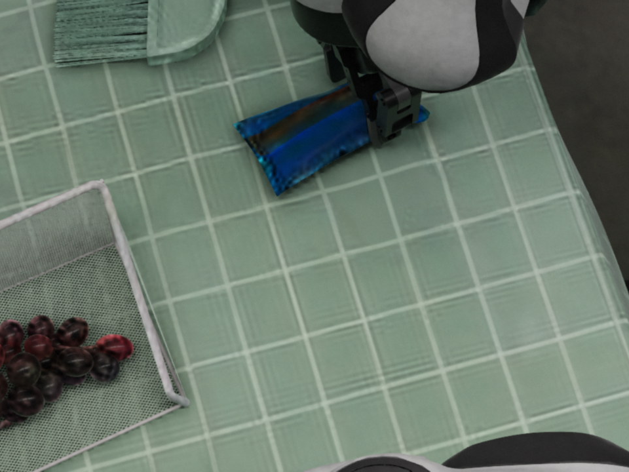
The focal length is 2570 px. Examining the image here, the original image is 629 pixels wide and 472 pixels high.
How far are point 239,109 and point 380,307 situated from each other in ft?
0.57

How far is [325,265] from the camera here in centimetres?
167.4

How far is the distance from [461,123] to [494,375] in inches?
7.10

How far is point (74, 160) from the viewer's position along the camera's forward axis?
171.2 centimetres

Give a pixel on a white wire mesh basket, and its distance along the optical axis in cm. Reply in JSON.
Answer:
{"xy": [147, 322], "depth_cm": 160.3}

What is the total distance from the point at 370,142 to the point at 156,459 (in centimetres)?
25.9

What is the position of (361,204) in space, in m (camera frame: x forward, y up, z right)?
(1.691, 0.020, 0.031)

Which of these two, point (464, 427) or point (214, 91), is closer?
point (464, 427)

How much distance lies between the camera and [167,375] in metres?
1.61

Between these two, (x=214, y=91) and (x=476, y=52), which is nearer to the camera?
(x=476, y=52)

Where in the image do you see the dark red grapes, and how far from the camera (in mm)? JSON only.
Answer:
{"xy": [30, 377], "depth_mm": 1608}

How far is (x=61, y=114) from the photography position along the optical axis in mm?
1726

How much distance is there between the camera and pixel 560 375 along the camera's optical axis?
163.7cm

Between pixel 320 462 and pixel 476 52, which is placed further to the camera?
pixel 320 462

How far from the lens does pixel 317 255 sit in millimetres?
1677

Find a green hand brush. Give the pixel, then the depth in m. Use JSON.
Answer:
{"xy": [186, 31], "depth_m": 1.733}

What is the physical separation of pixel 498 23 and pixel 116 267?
0.40 meters

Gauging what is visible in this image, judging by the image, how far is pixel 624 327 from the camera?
5.409 feet

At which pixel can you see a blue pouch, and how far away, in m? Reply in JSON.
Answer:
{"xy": [315, 145], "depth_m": 1.688}

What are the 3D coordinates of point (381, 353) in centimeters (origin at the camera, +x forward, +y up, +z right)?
(164.8, -7.5, 4.3)

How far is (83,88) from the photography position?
173.4 cm
